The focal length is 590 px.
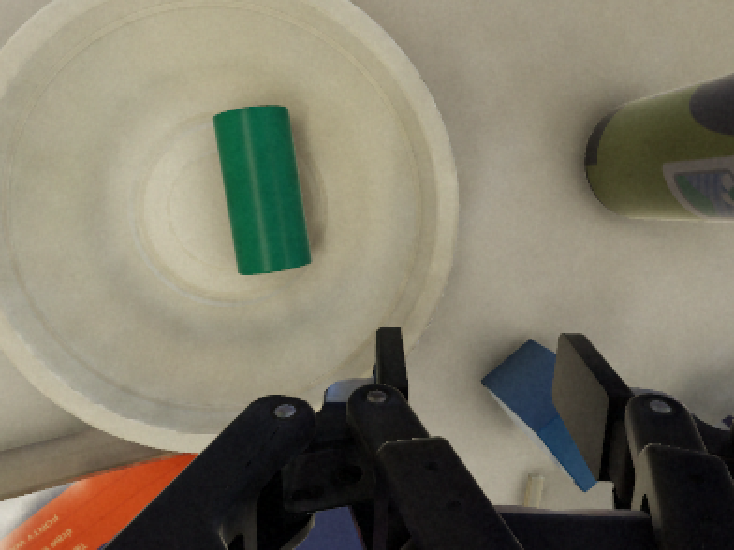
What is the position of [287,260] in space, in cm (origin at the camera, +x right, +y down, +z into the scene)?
(-2.9, -0.5, 21.7)

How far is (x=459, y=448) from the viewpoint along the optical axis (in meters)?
0.267

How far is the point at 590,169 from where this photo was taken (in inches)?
9.85

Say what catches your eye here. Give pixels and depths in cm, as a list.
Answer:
- green cylinder [263, 214]: 21.3 cm

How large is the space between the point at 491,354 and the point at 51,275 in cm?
17.8

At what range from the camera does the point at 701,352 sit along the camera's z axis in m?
0.277

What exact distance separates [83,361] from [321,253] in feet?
0.320

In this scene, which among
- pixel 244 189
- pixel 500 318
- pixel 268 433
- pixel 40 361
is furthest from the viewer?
pixel 500 318

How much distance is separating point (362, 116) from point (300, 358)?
92 mm

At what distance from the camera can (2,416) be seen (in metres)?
0.240

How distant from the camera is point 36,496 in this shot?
20.0cm

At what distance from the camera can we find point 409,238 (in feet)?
0.669

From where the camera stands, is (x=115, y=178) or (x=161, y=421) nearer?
(x=161, y=421)

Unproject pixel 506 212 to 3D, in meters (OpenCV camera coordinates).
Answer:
(0.061, -0.027, 0.256)

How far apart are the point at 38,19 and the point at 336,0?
0.088 meters

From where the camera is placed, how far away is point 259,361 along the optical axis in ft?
0.737

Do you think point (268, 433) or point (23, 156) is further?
point (23, 156)

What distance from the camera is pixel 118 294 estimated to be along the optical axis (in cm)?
22.9
